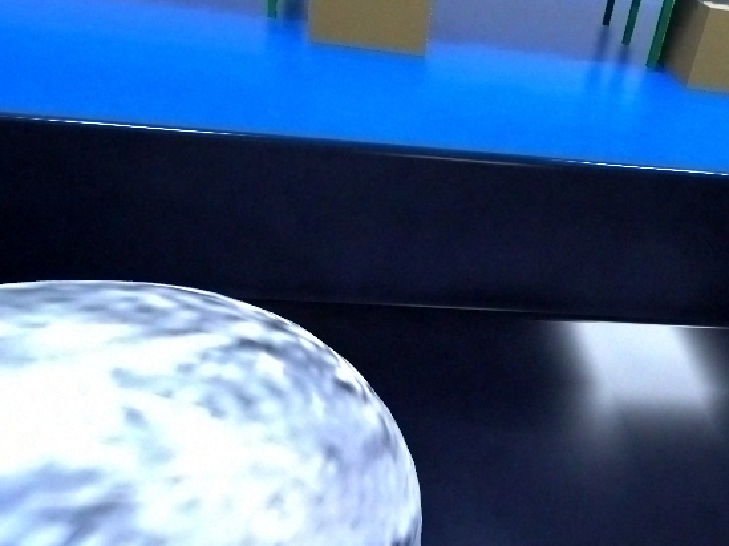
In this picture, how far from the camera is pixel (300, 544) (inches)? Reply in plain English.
Roughly 4.1 inches.
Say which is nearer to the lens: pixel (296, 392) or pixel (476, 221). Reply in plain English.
Pretty sure it's pixel (296, 392).
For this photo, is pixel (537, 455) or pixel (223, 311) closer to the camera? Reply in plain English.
Pixel (223, 311).
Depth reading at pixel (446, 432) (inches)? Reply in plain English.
I'd say 7.5 inches.
